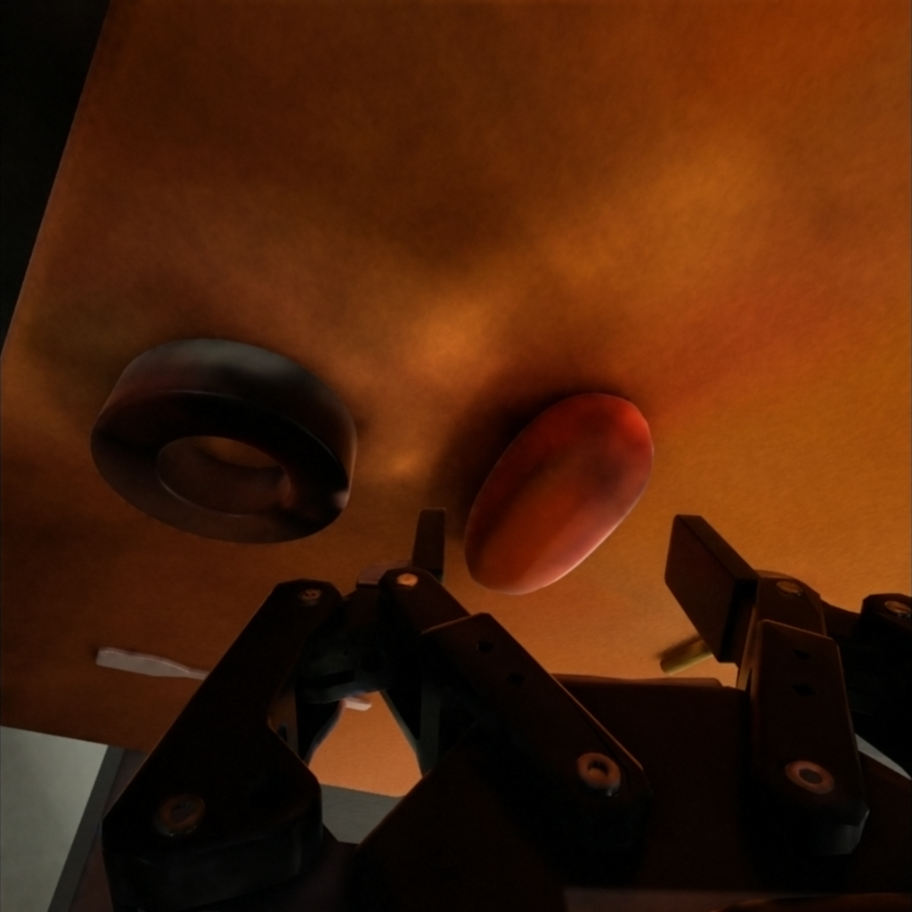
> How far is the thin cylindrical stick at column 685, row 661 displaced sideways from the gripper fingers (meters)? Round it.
0.08 meters right
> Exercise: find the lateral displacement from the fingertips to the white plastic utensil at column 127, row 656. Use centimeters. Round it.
19 centimeters left
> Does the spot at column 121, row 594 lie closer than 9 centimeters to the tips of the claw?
No
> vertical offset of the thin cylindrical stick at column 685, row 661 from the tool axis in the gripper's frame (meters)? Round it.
0.10 meters down
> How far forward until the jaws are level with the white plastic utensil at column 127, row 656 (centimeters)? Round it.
Approx. 10 centimeters
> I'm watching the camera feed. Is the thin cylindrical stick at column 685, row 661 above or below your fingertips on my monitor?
Below
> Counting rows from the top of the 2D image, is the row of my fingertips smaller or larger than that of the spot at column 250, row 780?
Smaller
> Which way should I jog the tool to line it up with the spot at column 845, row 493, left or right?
Right
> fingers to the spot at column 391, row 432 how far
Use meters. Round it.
Approx. 0.06 meters
